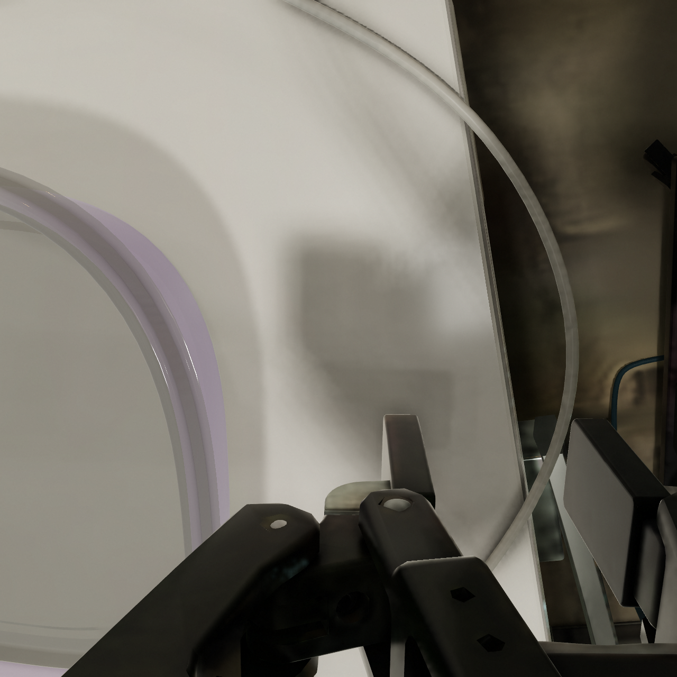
To be level with the spot at (180,112), the gripper must still advance 4.5 centimetres.
To be level with the spot at (282,266), the gripper must still advance 4.0 centimetres.
To be level with the spot at (448,2), the gripper must still advance 3.5 centimetres.
Taken left-right from the claw, the spot at (180,112) is located 7.2 centimetres left.
The lateral offset of the spot at (282,266) from the gripper fingertips is 4.7 centimetres left.
